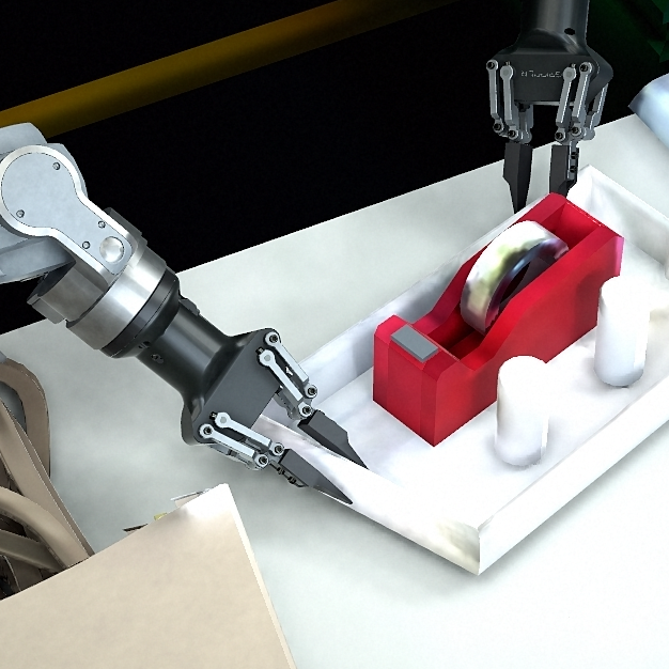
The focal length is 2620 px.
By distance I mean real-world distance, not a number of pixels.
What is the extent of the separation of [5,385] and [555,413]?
39.2 cm

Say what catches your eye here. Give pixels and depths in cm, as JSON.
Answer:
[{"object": "red tape dispenser", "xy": [531, 304], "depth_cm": 179.4}, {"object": "white cylinder", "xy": [621, 332], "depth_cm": 180.2}]

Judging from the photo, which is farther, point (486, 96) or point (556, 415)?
point (486, 96)

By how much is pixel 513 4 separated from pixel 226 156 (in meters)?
0.42

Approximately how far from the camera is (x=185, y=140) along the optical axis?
3152 millimetres

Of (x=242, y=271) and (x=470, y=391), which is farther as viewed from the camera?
(x=242, y=271)

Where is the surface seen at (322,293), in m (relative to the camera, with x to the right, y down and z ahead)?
(-0.009, -0.030, 1.925)

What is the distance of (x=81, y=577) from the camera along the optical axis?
1.62 m

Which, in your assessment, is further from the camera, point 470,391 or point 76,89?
point 76,89

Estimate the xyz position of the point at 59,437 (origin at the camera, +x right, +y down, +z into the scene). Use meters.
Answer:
(-0.193, 0.072, 1.839)

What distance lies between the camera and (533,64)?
1924 mm

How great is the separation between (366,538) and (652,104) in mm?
461

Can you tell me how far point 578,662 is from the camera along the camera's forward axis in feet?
5.56

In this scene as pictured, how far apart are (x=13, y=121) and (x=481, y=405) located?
4.855 ft

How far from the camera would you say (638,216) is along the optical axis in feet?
6.31

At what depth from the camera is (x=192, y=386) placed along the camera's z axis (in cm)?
171.3

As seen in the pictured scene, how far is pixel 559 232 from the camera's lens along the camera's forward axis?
1.86 meters

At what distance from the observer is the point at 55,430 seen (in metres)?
1.84
